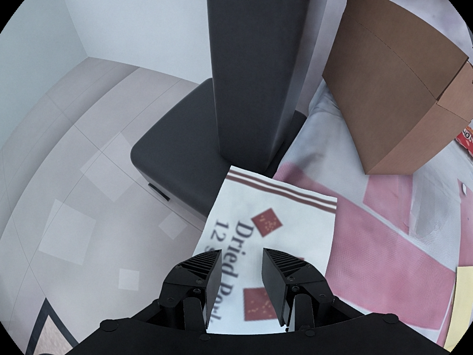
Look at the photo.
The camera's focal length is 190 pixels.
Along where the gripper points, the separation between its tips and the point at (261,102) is 128 millimeters.
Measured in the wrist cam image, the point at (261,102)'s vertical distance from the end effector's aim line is 192 millimeters up.
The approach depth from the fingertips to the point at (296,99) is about 224 millimeters.
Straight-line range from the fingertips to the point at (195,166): 385 millimeters.
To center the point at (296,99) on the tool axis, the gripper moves 127 millimeters right and 250 millimeters up.
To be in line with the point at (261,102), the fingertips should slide 34 millimeters right.
